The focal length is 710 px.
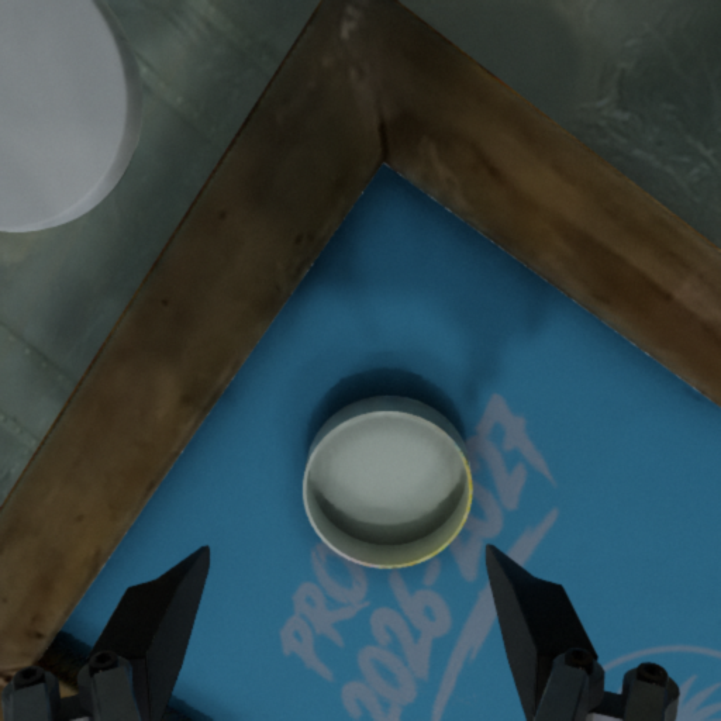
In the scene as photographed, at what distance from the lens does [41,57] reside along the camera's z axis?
0.711 ft

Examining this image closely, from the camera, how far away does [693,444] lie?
0.253 metres

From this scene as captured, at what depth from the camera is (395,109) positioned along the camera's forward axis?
0.700 feet

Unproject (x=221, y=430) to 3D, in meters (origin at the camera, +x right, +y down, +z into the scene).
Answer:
(-0.050, 0.025, 0.256)

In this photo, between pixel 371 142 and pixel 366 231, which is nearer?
pixel 371 142

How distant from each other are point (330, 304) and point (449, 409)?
0.056 metres

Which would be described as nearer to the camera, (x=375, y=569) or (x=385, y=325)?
(x=385, y=325)

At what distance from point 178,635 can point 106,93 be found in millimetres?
159

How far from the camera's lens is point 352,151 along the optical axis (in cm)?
21.6

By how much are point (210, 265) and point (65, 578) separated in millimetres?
125

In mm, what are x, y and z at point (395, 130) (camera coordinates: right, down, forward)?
(10, -69, 215)

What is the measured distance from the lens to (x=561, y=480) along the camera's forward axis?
0.258m

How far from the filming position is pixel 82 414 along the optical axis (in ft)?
0.782

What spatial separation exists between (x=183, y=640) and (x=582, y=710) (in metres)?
0.096

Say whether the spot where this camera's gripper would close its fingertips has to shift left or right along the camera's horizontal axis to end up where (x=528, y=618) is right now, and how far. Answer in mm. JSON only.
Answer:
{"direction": "right", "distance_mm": 41}

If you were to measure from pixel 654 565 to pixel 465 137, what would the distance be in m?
0.170

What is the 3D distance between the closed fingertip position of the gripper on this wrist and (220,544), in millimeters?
76

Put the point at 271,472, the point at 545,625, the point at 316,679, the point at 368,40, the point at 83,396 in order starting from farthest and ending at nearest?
the point at 316,679, the point at 271,472, the point at 83,396, the point at 368,40, the point at 545,625

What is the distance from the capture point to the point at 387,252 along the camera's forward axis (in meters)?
0.239

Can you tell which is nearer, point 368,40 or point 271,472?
point 368,40

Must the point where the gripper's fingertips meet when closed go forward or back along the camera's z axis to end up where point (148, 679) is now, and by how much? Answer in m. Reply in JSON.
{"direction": "back", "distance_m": 0.064}

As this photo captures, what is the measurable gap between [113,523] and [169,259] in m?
0.094

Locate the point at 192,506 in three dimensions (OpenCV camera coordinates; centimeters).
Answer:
(-6.2, 5.4, 26.4)

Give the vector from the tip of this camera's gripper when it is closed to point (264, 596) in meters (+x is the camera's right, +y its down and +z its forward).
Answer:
(-0.033, 0.035, 0.061)

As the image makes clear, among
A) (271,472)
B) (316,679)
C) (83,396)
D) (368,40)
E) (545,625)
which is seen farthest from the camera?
(316,679)

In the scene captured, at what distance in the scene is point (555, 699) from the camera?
121mm

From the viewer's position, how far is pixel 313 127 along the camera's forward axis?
21.5cm
